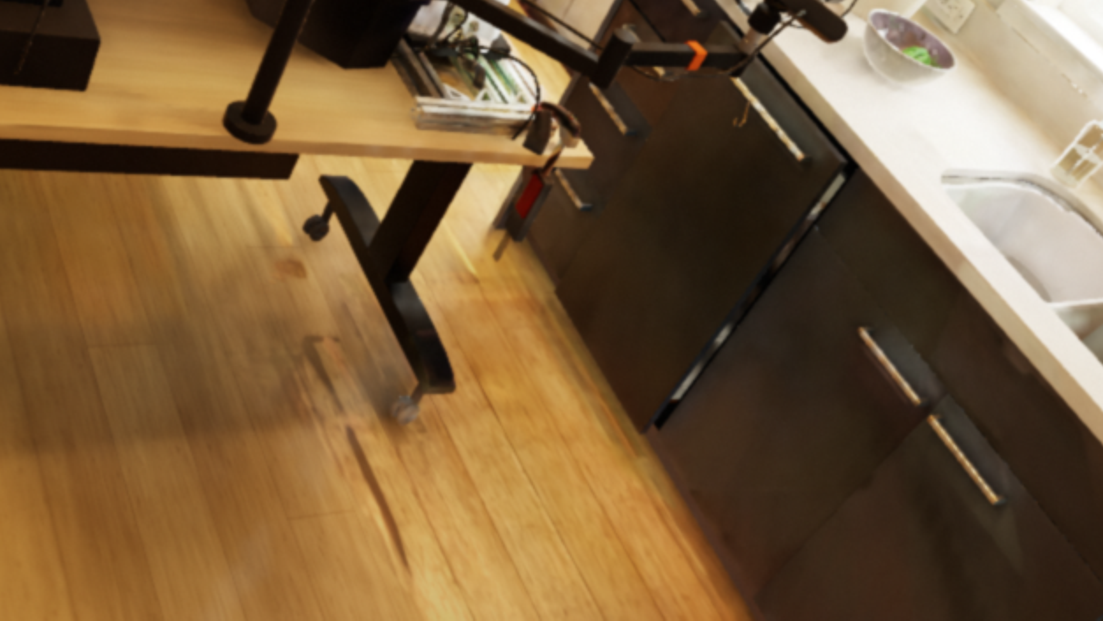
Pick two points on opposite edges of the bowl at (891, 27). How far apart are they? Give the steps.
Real span ≈ 17.2 cm
Opposite edges: (865, 26), (941, 77)
Span in the image = √((941 - 865)² + (77 - 26)²) = 92 px
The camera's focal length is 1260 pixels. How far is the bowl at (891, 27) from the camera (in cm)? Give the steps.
Distance from the camera = focal length · real span / span in the image = 1260 · 17.2 / 92 = 235.6 cm
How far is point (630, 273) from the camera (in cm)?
267.2
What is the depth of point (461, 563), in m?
2.353
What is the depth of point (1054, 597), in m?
1.919
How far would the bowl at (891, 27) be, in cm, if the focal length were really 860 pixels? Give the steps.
Distance from the camera = focal length · real span / span in the image = 860 · 17.2 / 92 = 160.8 cm
